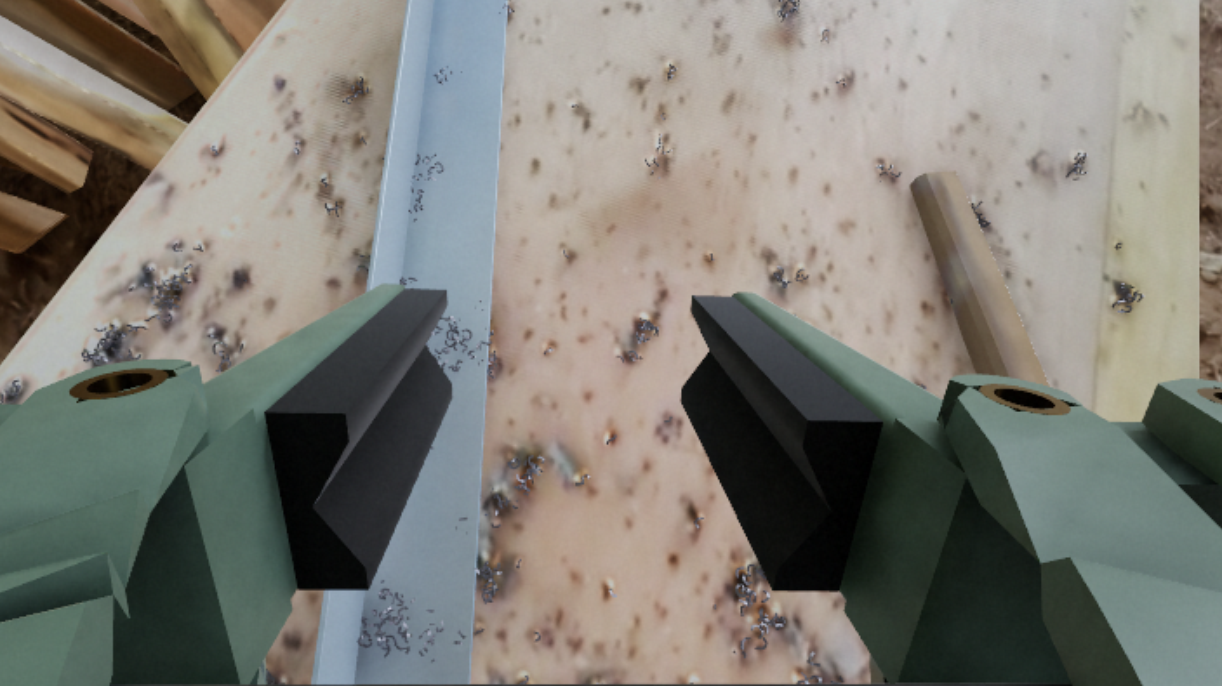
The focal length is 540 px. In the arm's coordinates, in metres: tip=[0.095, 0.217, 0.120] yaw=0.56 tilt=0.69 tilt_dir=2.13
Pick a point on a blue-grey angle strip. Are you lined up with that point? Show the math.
Blue-grey angle strip: pixel (423, 549)
Where the gripper would land if lowered vertically: (562, 417)
Offset right in the picture ≈ -0.037 m
Offset up in the picture ≈ -0.038 m
Picture right, in the arm's axes = (cos(yaw), sin(yaw)) = (cos(0.56), sin(0.56)) = (0.847, 0.531)
Picture up, in the arm's axes = (-sin(yaw), cos(yaw)) = (-0.531, 0.847)
Move = offset right × picture right + offset up × picture up = -0.037 × (0.847, 0.531) + (-0.038) × (-0.531, 0.847) = (-0.011, -0.052) m
Target = tip + move = (0.095, 0.217) + (-0.011, -0.052) = (0.084, 0.165) m
Length of the move = √((-0.011)² + (-0.052)²) = 0.053 m
Lined up (within 0.02 m)? 0.053 ≥ 0.02, so no
